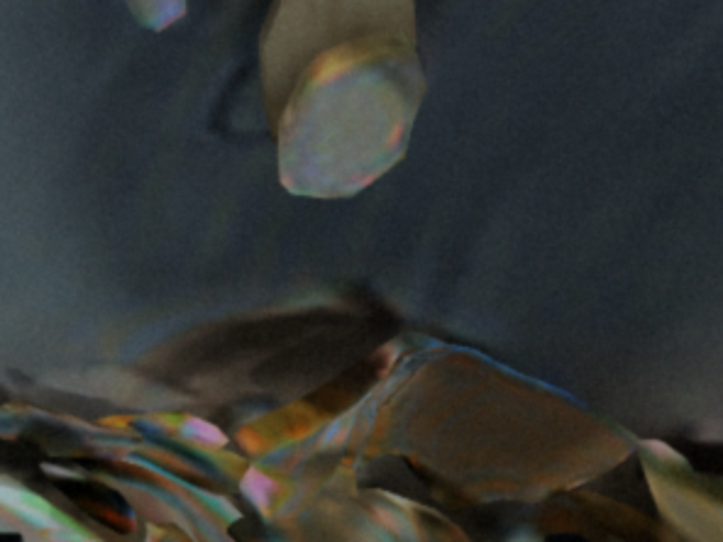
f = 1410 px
So how far away from us is the spot at pixel (x=157, y=333) in this picture? Report lengths in millimetres.
179
Distance, the spot at pixel (x=152, y=274) to the spot at pixel (x=638, y=81)? Report lengths in millimetres.
62
Report the depth value at the spot at pixel (x=103, y=157). Report lengths in millimetres.
158
